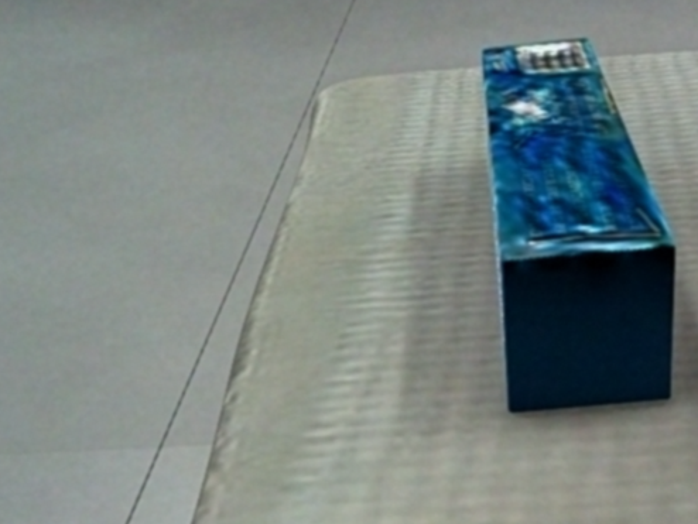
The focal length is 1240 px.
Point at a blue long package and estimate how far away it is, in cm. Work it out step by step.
Pixel: (619, 293)
Opposite edges: (493, 230), (663, 216)
Span in pixels = sqrt((663 - 493)^2 + (230 - 216)^2) = 171 px
Physical span ≈ 5.1 cm
Distance from the camera = focal length * physical span / span in pixels = 1240 * 5.1 / 171 = 37.0 cm
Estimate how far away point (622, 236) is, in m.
0.359
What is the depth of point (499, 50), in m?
0.524
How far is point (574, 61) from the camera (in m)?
0.504
